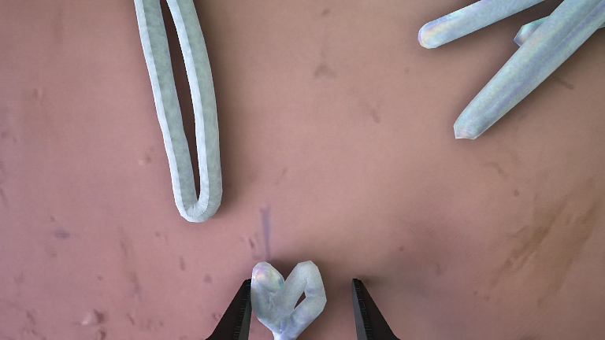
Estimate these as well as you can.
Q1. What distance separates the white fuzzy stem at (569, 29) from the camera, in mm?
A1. About 97 millimetres from the camera.

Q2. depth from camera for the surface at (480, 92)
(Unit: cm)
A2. Its depth is about 11.0 centimetres.

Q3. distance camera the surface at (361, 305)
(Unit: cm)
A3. Maybe 11.1 centimetres.

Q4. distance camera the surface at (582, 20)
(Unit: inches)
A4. The surface at (582, 20) sits about 3.8 inches away.

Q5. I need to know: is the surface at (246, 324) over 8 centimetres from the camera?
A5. Yes.

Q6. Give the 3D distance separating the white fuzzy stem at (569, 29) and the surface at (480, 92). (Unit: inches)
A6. The distance is about 1.1 inches.

